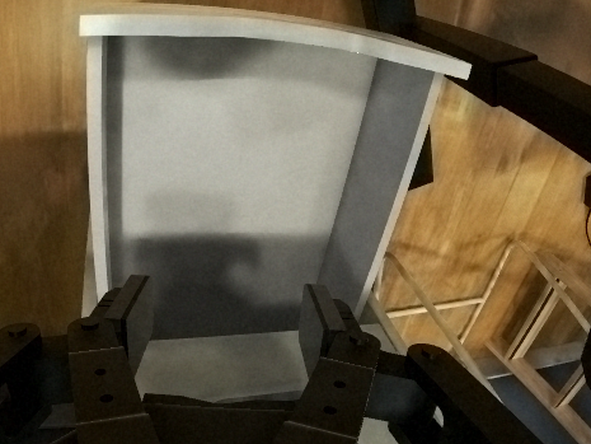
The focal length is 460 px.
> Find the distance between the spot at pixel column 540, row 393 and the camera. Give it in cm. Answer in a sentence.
The distance from the camera to the spot at pixel column 540, row 393 is 138.0 centimetres.
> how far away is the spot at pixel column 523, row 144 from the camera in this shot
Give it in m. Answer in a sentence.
The estimated depth of the spot at pixel column 523, row 144 from the camera is 1.122 metres.
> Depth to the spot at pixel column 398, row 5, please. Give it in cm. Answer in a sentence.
Along the camera's viewing axis, the spot at pixel column 398, row 5 is 68.6 centimetres out.
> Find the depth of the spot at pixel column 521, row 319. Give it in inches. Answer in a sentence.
Along the camera's viewing axis, the spot at pixel column 521, row 319 is 62.9 inches out.
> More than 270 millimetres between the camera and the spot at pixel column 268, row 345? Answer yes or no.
Yes.
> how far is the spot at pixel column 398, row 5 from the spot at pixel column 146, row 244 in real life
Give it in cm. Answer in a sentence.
A string stretched from the spot at pixel column 146, row 244 to the spot at pixel column 398, row 5 would measure 53.6 centimetres.
